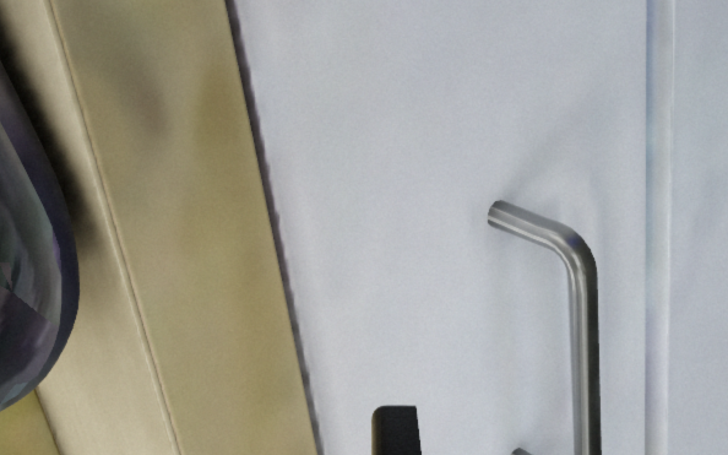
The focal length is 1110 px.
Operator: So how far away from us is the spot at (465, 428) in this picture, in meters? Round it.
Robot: 0.35
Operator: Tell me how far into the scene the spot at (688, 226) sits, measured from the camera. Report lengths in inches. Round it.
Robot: 16
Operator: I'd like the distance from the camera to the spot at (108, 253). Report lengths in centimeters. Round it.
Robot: 24
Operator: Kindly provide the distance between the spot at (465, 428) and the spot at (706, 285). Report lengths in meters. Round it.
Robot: 0.13
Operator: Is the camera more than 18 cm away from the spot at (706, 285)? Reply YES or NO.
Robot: YES
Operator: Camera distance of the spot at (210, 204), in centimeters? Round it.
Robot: 25
